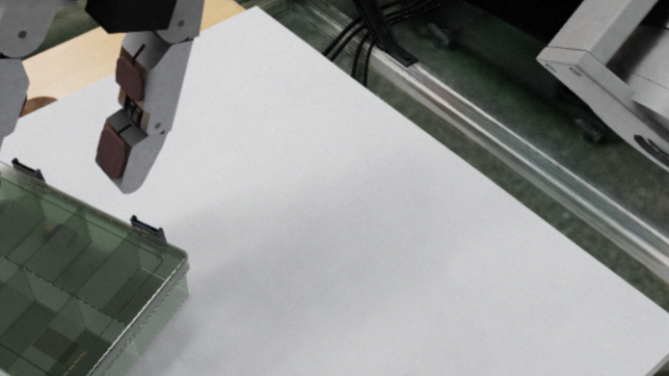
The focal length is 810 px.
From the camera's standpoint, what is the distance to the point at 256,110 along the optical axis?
2.376ft

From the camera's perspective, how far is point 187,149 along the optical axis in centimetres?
68.9

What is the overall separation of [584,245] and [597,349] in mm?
990

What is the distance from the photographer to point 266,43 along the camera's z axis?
0.789m

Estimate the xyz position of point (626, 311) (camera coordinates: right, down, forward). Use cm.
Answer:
(20.2, 8.5, 59.1)

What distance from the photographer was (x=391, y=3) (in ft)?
6.450

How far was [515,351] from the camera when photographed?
56.8 centimetres

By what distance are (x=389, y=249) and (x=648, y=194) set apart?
1133 millimetres

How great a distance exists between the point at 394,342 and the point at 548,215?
3.480 feet

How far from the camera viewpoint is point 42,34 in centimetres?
41.6

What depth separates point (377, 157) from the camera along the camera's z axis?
0.687m

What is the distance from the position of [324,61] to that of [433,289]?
0.272 meters

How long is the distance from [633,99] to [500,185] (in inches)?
52.10

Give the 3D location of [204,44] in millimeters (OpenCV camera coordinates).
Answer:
(-128, -141, 787)

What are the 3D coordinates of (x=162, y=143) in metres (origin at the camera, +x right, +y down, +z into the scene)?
(-0.119, -0.031, 0.555)

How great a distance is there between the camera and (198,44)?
78.7 centimetres

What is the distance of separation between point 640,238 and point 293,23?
926 mm

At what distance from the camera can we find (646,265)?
148.2 cm
